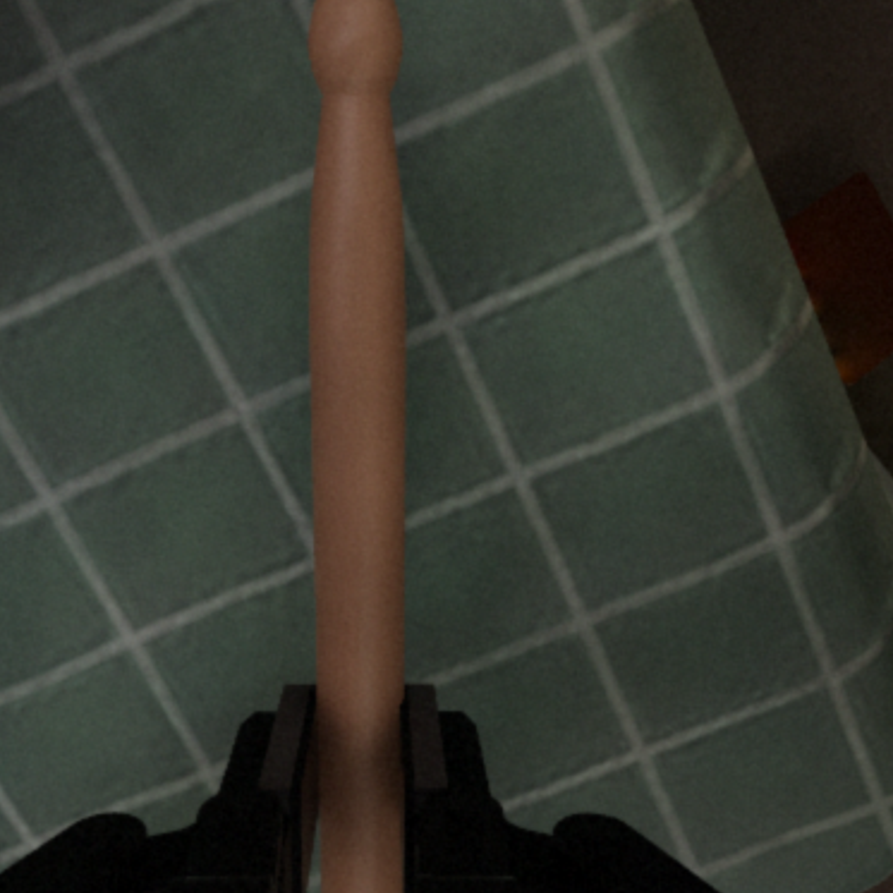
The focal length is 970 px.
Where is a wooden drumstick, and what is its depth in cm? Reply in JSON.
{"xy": [369, 245], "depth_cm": 14.7}
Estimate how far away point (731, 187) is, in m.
0.210
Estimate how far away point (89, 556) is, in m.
0.219
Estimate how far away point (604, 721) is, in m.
0.232
